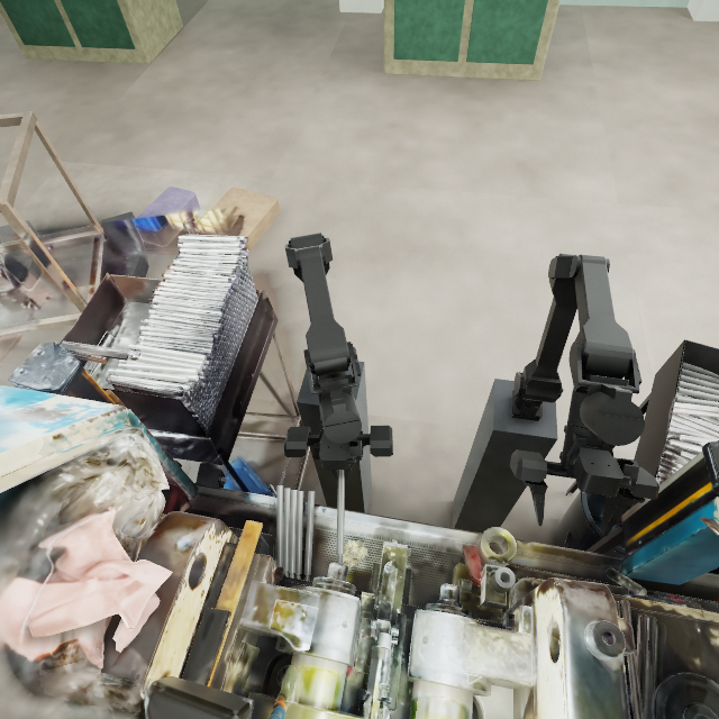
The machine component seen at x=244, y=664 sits 0.69 m from the camera.
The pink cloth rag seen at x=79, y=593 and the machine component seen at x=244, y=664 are 0.29 m apart.
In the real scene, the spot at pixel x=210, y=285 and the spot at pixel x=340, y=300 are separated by 1.43 m, point to point.
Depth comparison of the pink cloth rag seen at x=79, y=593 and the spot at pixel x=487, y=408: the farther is the spot at pixel x=487, y=408.
